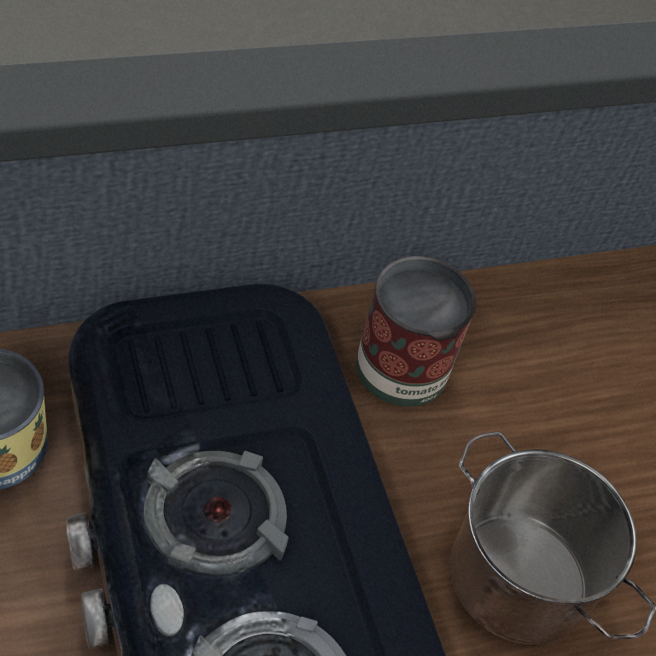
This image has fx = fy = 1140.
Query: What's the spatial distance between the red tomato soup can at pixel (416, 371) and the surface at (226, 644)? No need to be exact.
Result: 22 cm.
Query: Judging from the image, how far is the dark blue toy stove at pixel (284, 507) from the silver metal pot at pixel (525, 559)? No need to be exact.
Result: 16 cm.
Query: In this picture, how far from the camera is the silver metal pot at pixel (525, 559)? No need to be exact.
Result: 68 cm.
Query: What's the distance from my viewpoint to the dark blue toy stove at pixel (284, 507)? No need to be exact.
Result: 62 cm.
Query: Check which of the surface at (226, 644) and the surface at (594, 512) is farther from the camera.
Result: The surface at (594, 512).
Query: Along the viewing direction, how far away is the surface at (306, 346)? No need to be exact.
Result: 70 cm.
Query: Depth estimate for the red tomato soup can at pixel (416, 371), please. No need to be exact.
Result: 71 cm.
